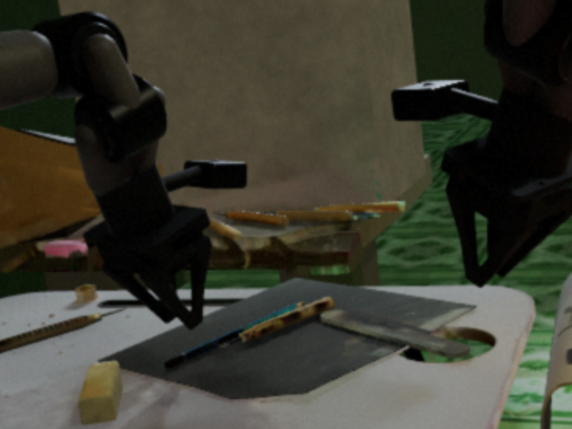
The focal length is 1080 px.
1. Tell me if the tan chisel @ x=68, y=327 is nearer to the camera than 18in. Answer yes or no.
No.
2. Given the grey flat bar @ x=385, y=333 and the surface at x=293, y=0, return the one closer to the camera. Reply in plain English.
Between the grey flat bar @ x=385, y=333 and the surface at x=293, y=0, the lens is nearest to the grey flat bar @ x=385, y=333.
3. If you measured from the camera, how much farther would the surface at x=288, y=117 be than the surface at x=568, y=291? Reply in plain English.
Measured from the camera, the surface at x=288, y=117 sits behind the surface at x=568, y=291 by 9.3in.
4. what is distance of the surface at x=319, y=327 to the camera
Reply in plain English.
The picture puts the surface at x=319, y=327 at a depth of 38.9in.
